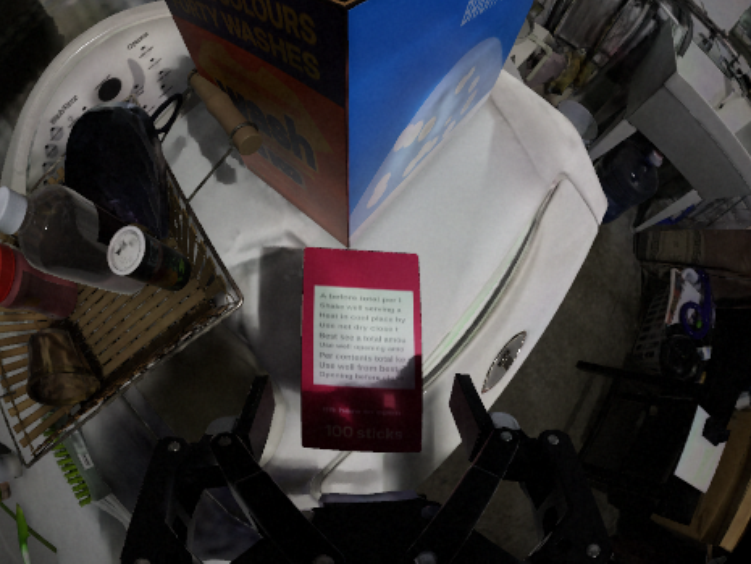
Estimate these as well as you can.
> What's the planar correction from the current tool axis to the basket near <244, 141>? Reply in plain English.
I'd say 7.3cm left and 11.2cm up.
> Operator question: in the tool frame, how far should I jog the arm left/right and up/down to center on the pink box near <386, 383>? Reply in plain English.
Shift 1.4cm right and 1.4cm down.
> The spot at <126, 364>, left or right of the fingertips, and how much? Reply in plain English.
24.5cm left, roughly.
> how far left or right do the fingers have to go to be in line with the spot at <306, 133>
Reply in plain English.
Looks like 3.2cm left.
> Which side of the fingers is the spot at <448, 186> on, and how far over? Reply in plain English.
10.5cm right or so.
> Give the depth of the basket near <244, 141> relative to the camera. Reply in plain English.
Approximately 19.8cm.
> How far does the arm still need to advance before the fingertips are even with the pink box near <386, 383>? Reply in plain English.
Roughly 0.9cm.
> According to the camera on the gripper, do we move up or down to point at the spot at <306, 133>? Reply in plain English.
The answer is up.
